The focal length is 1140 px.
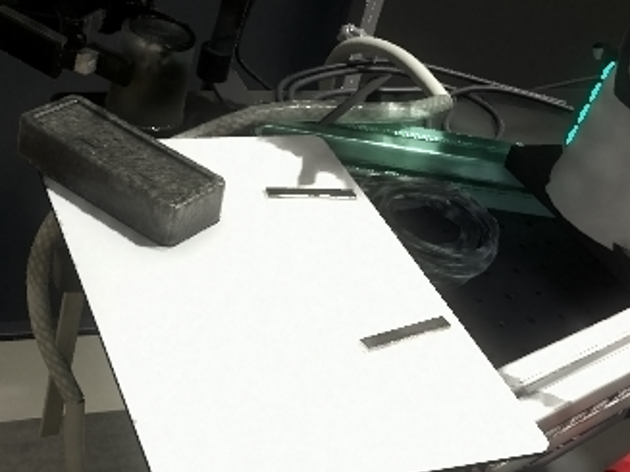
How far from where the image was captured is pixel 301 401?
0.56 meters

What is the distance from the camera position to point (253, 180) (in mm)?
716

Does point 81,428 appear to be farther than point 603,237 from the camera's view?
Yes

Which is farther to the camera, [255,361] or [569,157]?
[569,157]

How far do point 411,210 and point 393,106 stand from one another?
0.08 m

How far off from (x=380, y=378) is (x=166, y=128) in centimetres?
34.7

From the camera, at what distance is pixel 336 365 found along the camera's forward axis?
0.59 metres

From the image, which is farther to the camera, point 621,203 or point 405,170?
point 405,170

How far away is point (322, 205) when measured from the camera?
709 mm

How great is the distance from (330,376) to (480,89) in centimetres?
53.0

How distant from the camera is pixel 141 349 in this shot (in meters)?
0.56

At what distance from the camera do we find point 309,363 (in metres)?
0.58

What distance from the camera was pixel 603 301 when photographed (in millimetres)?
790

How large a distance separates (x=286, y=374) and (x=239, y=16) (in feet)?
1.39

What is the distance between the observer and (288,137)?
77.0 cm

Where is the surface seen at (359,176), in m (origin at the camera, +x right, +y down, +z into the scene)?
(0.032, -0.043, 0.821)

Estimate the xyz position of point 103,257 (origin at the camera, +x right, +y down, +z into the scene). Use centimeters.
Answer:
(-11.6, 1.2, 61.9)
